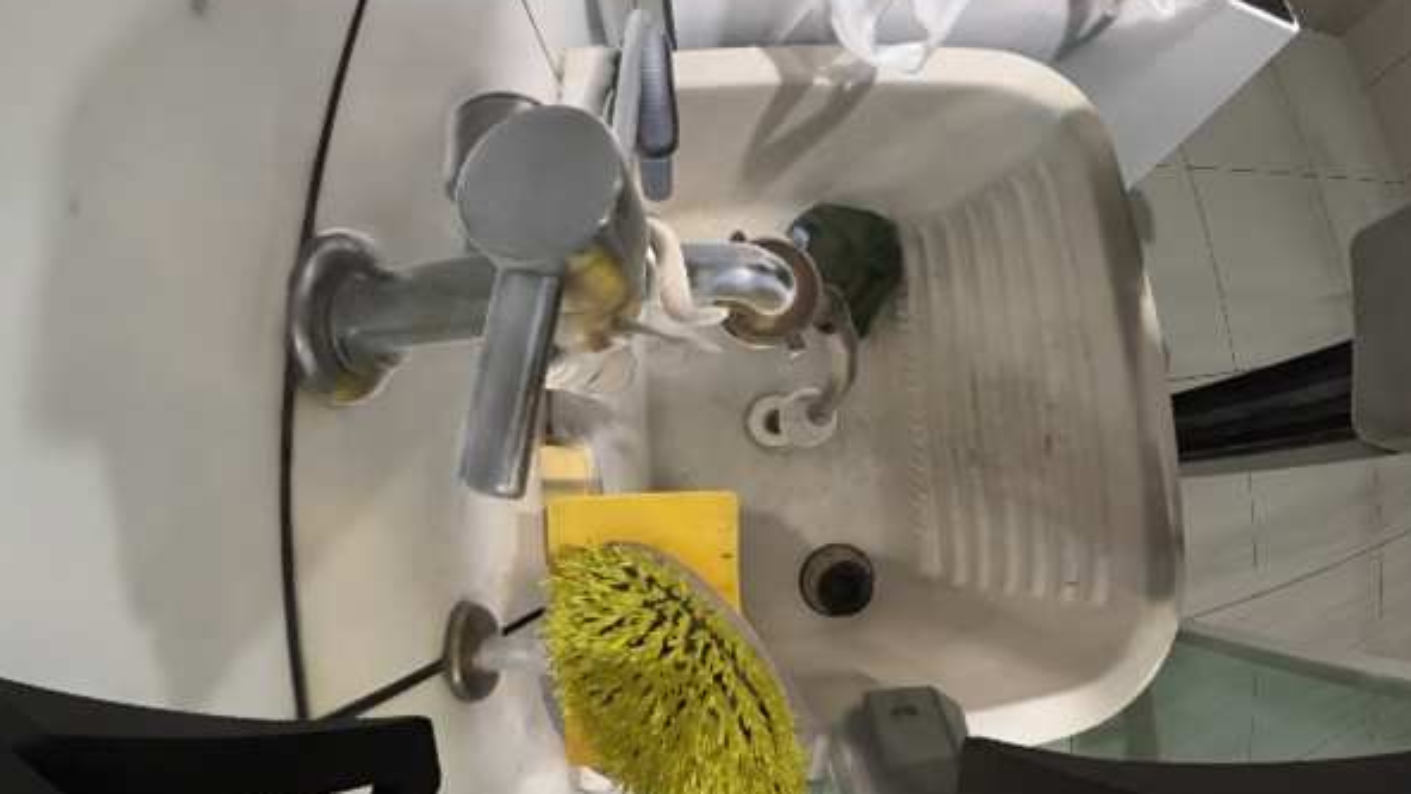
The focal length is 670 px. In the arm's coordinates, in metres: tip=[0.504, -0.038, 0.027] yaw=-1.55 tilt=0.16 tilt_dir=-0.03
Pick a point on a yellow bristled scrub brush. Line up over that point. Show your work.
Yellow bristled scrub brush: at (675, 723)
Where the gripper would land: (719, 635)
Error right in the picture: about -0.015 m
Error up in the picture: about -0.031 m
Picture right, in the arm's axes = (cos(yaw), sin(yaw)) = (cos(-1.55), sin(-1.55)) = (0.021, -1.000)
Picture up, in the arm's axes = (-sin(yaw), cos(yaw)) = (1.000, 0.021)
Move = error right * picture right + error up * picture up = -0.015 * (0.021, -1.000) + (-0.031) * (1.000, 0.021) = (-0.031, 0.014) m
Goal = tip + move = (0.504, -0.038) + (-0.031, 0.014) = (0.473, -0.024) m
Distance to move = sqrt((-0.031)^2 + 0.014^2) = 0.034 m
Lined up already (within 0.02 m)? 0.034 >= 0.02, so no
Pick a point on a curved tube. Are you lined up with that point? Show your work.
Curved tube: at (797, 425)
Where the gripper would land: (719, 635)
Error right in the picture: about 0.032 m
Error up in the picture: about 0.078 m
Picture right, in the arm's axes = (cos(yaw), sin(yaw)) = (cos(-1.55), sin(-1.55)) = (0.021, -1.000)
Picture up, in the arm's axes = (-sin(yaw), cos(yaw)) = (1.000, 0.021)
Move = error right * picture right + error up * picture up = 0.032 * (0.021, -1.000) + 0.078 * (1.000, 0.021) = (0.079, -0.030) m
Goal = tip + move = (0.504, -0.038) + (0.079, -0.030) = (0.583, -0.068) m
Distance to move = sqrt(0.079^2 + (-0.030)^2) = 0.085 m
Lined up (within 0.02 m)? 0.085 >= 0.02, so no
